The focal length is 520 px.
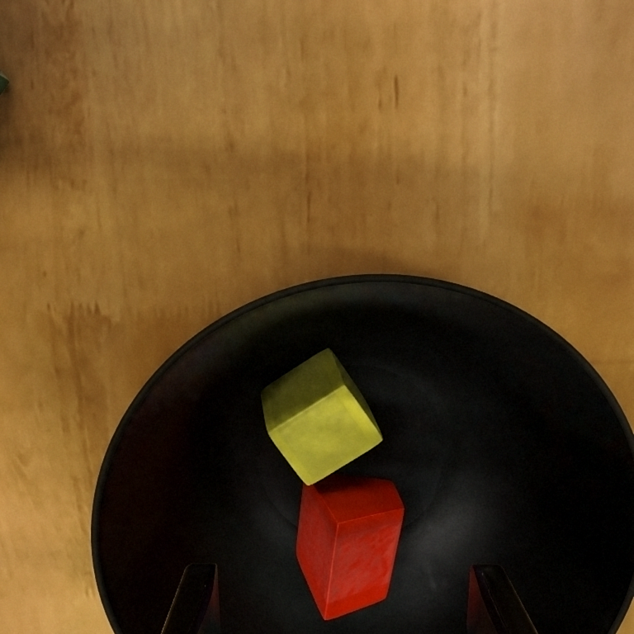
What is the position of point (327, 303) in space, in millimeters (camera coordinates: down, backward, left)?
(-5, -187, -4)

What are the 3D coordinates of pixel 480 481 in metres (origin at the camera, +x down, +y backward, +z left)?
(0.070, -0.221, -0.070)

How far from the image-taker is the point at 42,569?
232mm

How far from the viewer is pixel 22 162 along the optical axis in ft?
0.643

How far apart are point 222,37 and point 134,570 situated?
191mm

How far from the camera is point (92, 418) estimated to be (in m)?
0.218

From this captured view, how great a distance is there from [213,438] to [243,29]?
157mm

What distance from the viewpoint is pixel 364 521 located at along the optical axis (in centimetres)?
19.0

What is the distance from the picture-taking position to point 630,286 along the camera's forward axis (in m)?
0.212

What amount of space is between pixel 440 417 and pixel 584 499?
0.194 ft

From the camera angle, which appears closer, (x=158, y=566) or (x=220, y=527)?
(x=158, y=566)

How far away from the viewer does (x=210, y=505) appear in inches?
8.45

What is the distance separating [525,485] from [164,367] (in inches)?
5.96

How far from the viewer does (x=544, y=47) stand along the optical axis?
0.193 m

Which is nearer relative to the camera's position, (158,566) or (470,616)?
(470,616)

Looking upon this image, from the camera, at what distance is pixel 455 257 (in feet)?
0.682

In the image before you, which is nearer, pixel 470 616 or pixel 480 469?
pixel 470 616
